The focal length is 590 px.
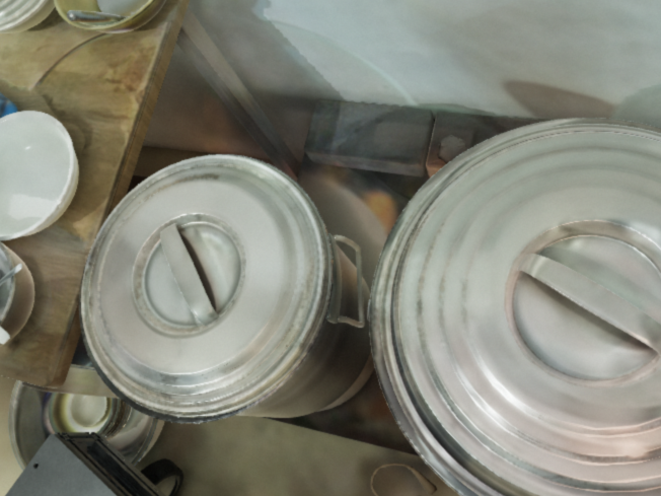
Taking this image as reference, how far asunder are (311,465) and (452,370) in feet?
2.971

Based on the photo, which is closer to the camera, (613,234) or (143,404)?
(613,234)

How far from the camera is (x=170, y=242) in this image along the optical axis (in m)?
0.654

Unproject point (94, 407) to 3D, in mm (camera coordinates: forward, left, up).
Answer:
(1405, 557, -378)

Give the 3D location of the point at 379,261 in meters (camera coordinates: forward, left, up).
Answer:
(0.605, -0.051, -0.014)

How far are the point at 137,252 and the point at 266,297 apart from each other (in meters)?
0.168

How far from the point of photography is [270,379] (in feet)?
2.001

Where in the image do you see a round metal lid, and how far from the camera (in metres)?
[229,317], 0.621 metres

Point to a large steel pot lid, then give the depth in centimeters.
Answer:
(536, 269), 50.4 centimeters

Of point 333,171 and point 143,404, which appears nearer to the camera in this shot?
point 143,404

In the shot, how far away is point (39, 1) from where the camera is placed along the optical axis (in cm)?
82.3

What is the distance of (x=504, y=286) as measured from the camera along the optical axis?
51.5 cm

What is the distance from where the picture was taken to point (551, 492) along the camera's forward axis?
1.533 feet

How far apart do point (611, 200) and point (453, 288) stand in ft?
0.520

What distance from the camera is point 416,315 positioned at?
0.543 metres

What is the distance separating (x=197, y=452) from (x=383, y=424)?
22.88 inches

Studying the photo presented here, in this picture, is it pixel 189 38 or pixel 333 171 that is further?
pixel 333 171

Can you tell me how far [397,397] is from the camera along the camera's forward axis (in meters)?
0.547

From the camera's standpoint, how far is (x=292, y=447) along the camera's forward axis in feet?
4.406
